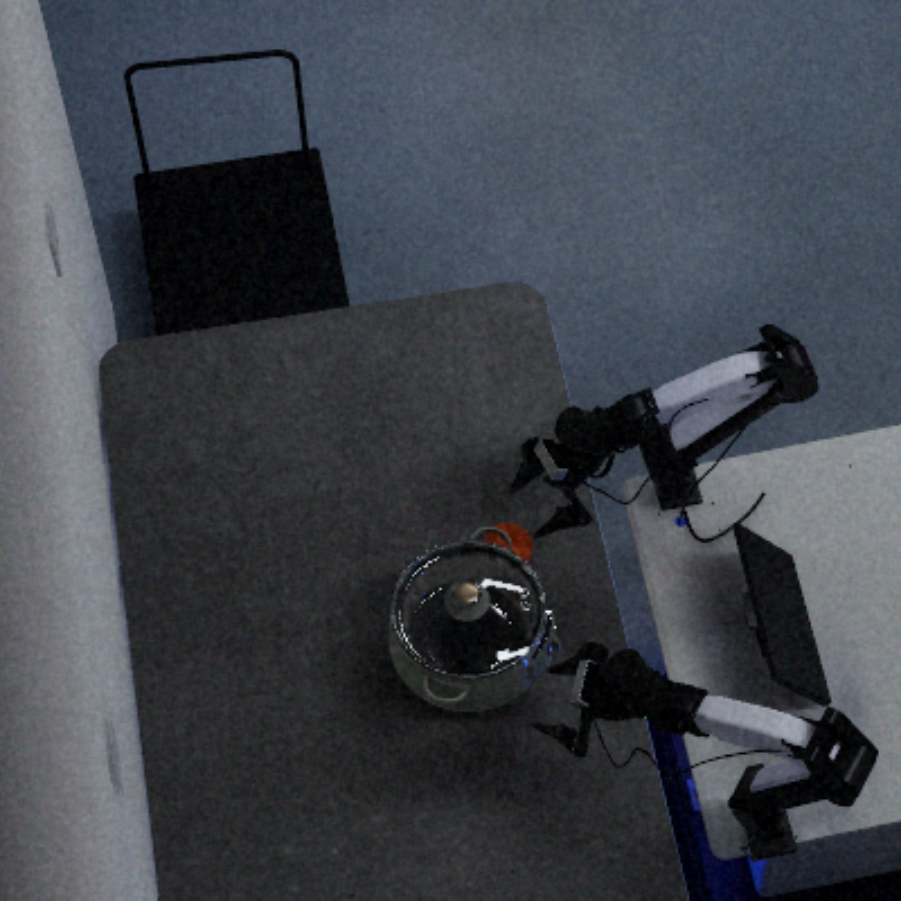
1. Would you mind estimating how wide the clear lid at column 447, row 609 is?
0.24 m
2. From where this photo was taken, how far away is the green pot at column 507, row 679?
3.77 m
